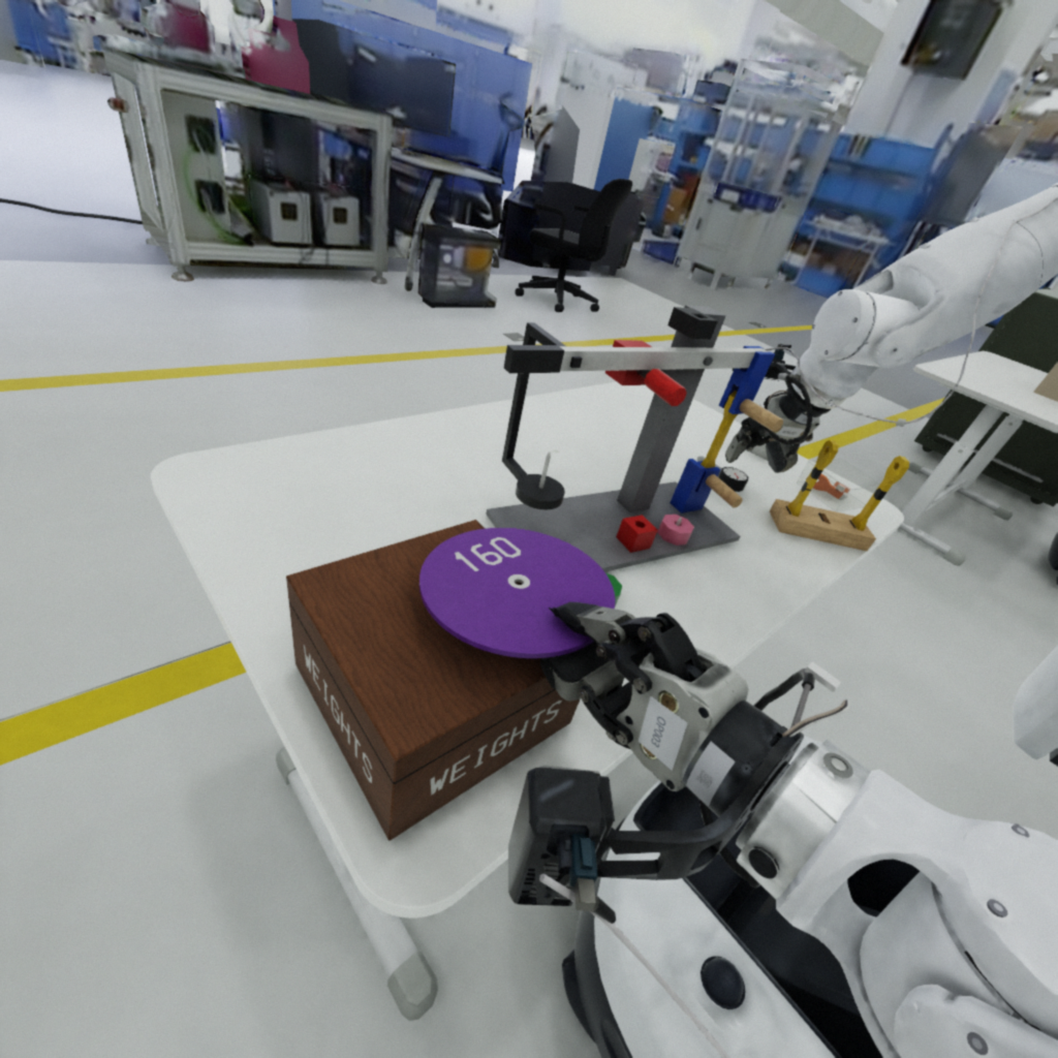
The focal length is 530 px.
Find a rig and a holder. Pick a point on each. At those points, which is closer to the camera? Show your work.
Rig: pixel (600, 527), depth: about 69.0 cm
Holder: pixel (820, 530), depth: about 77.8 cm
Compare the depths: 69.0 < 77.8
Answer: rig
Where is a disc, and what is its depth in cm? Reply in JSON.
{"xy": [449, 581], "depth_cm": 37.1}
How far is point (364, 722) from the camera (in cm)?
32.9
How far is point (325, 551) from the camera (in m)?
0.573
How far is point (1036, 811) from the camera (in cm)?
131.6
